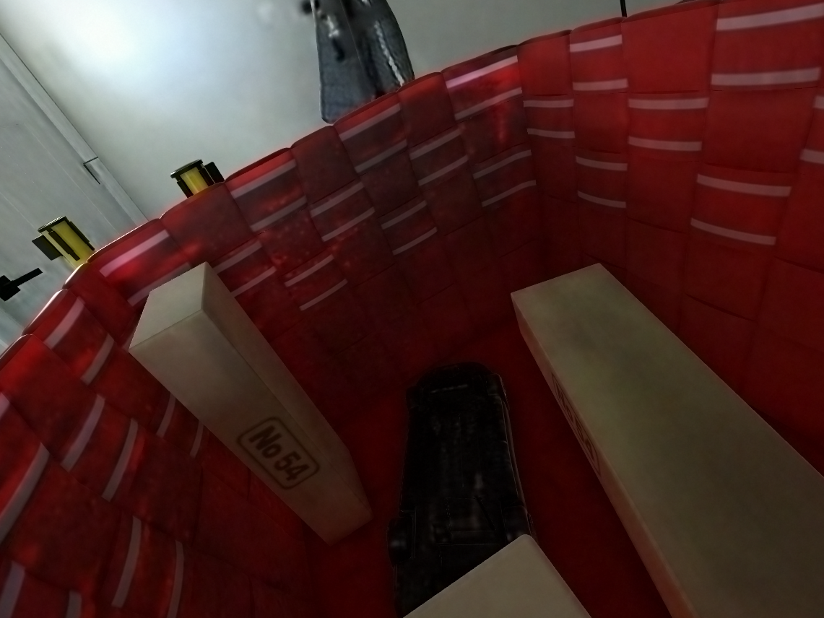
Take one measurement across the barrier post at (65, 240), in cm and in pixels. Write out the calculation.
Physical span ≈ 10.3 cm
Edge pixels: (49, 258), (78, 228)
Apparent span = sqrt((78 - 49)^2 + (258 - 228)^2) = 42 px
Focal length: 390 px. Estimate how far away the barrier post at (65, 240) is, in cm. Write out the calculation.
Distance from the camera = focal length * physical span / apparent span = 390 * 10.3 / 42 = 95.6 cm
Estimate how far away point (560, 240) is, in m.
0.129
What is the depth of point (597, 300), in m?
0.093
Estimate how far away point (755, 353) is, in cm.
8.6
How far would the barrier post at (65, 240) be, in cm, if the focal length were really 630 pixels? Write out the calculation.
Distance from the camera = focal length * physical span / apparent span = 630 * 10.3 / 42 = 154.5 cm
